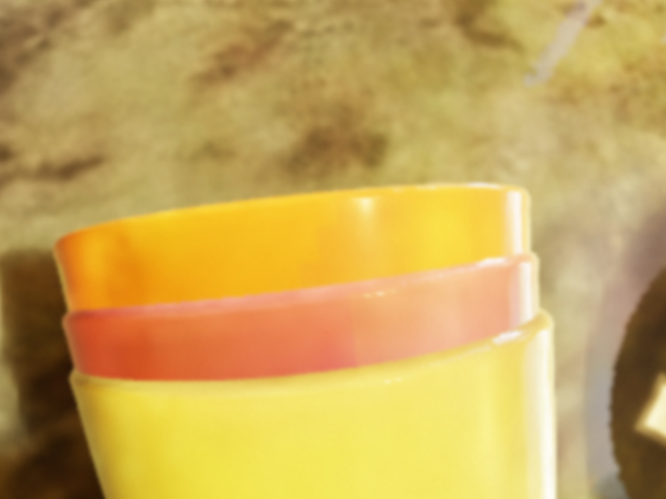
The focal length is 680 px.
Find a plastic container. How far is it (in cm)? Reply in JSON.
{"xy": [362, 239], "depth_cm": 7.2}
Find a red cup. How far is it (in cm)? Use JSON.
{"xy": [271, 345], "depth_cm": 6.9}
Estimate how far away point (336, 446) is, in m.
0.067
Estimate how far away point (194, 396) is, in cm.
6.9
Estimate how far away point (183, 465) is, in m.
0.070
